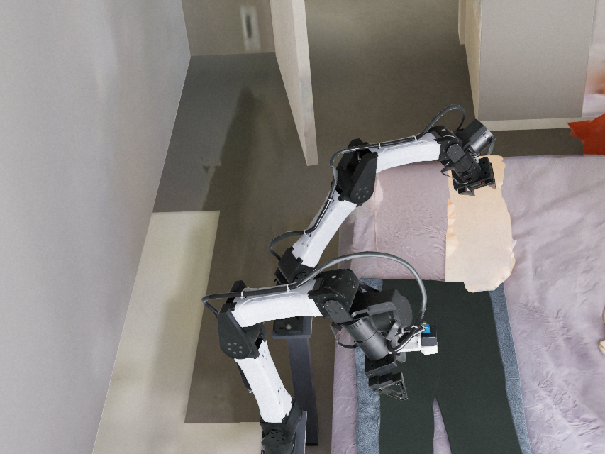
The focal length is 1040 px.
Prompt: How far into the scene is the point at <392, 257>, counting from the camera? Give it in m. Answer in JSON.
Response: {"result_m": 1.91}

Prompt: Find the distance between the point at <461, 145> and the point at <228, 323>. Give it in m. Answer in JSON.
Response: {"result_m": 0.84}

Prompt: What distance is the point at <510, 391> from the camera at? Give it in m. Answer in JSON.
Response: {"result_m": 2.36}

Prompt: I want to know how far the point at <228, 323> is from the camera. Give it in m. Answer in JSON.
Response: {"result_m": 1.97}

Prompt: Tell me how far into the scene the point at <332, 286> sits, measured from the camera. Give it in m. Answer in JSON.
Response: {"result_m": 1.87}

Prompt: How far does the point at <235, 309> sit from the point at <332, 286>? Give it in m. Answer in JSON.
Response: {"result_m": 0.21}

